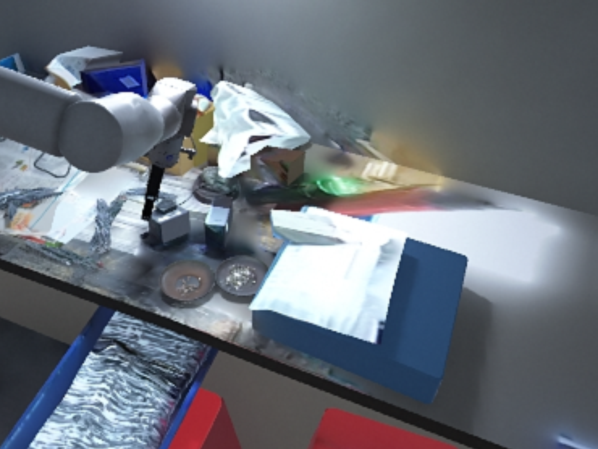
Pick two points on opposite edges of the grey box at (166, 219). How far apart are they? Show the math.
Actual size ~ 10.2 cm
Edges: (149, 228), (188, 210)
Apparent size = sqrt((188 - 149)**2 + (228 - 210)**2) = 43 px
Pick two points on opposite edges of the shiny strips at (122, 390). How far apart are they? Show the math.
Actual size ~ 16.6 cm
Edges: (77, 371), (148, 402)
Apparent size = sqrt((148 - 77)**2 + (402 - 371)**2) = 77 px
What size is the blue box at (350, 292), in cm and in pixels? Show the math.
Actual size ~ 35.8 cm
Edges: (273, 262), (452, 332)
Apparent size = sqrt((452 - 273)**2 + (332 - 262)**2) = 192 px
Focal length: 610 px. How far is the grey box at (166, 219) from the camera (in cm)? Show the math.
Depth = focal length * actual size / apparent size = 610 * 10.2 / 43 = 144.7 cm
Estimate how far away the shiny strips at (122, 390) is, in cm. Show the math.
Depth = focal length * actual size / apparent size = 610 * 16.6 / 77 = 131.5 cm
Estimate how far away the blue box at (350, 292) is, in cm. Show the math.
Depth = focal length * actual size / apparent size = 610 * 35.8 / 192 = 113.7 cm
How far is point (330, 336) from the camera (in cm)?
108.6
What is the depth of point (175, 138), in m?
1.091
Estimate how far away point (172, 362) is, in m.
1.281
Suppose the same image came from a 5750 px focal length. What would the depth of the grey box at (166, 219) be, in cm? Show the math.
Depth = focal length * actual size / apparent size = 5750 * 10.2 / 43 = 1364.0 cm
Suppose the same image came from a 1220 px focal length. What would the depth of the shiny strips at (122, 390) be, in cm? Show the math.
Depth = focal length * actual size / apparent size = 1220 * 16.6 / 77 = 263.0 cm
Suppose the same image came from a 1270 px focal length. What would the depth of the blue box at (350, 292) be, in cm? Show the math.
Depth = focal length * actual size / apparent size = 1270 * 35.8 / 192 = 236.8 cm
